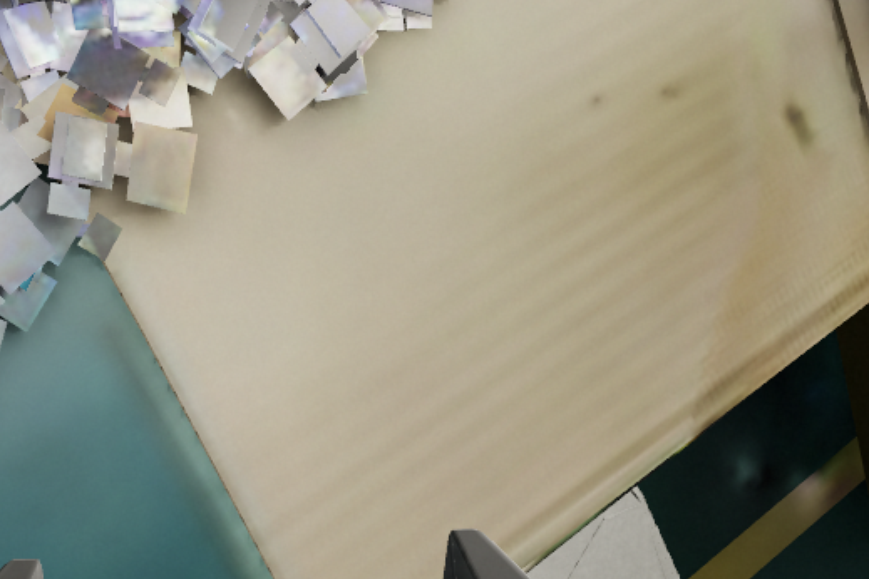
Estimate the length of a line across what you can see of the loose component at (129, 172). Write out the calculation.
Physical span ≈ 2.7 cm
Edge pixels: (48, 162), (190, 180)
Apparent span = √((190 − 48)² + (180 − 162)²) = 143 px
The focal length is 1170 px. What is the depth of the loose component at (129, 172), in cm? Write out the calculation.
Depth = focal length × physical span / apparent span = 1170 × 2.7 / 143 = 22.1 cm
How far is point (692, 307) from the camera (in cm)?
28.1
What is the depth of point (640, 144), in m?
0.272
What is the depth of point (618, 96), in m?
0.268
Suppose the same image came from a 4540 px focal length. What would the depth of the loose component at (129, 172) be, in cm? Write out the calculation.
Depth = focal length × physical span / apparent span = 4540 × 2.7 / 143 = 85.7 cm
